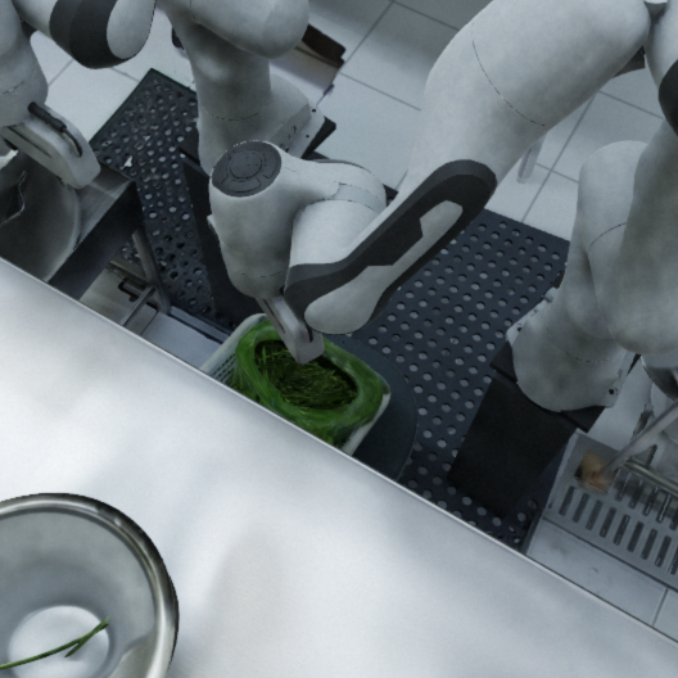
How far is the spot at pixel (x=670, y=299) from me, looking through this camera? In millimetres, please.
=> 836
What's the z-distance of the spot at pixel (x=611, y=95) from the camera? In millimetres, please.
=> 2151
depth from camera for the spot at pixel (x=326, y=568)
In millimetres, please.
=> 772
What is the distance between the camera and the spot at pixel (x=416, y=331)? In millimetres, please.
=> 1836
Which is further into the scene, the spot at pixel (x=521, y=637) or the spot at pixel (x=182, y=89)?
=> spot at pixel (x=182, y=89)
